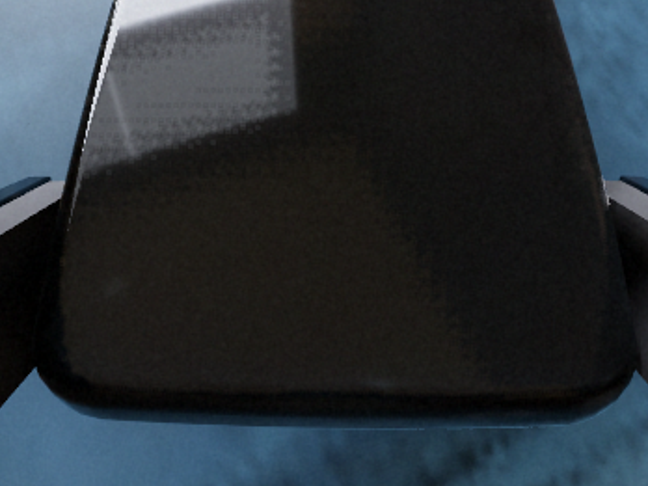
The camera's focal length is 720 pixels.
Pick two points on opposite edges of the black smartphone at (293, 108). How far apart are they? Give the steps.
Physical size ≈ 7.9 cm
Edges: (82, 108), (586, 108)
Size in pixels = 586 − 82 = 504 px
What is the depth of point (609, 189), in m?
0.106
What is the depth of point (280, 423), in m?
0.090
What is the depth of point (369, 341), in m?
0.089
